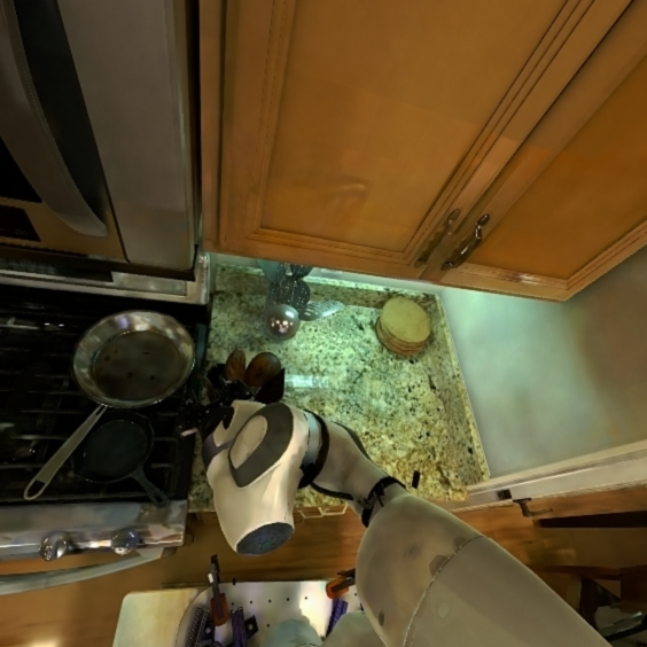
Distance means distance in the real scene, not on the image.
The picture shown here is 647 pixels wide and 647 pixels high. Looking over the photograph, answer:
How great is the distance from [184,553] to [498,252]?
164.4 centimetres

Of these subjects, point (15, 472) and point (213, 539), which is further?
point (213, 539)

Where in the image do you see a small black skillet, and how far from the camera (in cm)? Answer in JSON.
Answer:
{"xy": [133, 438], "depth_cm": 79.7}

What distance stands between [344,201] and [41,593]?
1772 millimetres

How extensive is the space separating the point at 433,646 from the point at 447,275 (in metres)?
0.536

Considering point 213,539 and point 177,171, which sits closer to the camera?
point 177,171

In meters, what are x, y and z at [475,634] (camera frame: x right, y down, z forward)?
(0.090, 0.185, 0.196)

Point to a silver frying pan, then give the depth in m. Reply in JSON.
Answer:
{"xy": [148, 374], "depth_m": 0.886}

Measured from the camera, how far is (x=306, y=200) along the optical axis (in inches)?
19.15

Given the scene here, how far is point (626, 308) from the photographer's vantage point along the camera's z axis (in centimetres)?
63.7

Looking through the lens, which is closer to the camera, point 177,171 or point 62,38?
point 62,38

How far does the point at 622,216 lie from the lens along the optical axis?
54.6 centimetres

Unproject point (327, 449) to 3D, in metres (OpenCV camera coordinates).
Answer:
(0.006, 0.164, 0.443)

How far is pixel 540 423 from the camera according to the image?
2.552 ft

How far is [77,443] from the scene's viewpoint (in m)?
0.701

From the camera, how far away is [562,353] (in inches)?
29.49

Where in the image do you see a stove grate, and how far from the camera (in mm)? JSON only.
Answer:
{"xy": [48, 433], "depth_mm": 770}

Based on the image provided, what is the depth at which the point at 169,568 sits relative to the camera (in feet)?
4.589

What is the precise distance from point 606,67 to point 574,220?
0.780 feet

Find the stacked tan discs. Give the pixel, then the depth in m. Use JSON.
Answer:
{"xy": [396, 310], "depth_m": 1.160}

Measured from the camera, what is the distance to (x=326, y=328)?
114.8cm
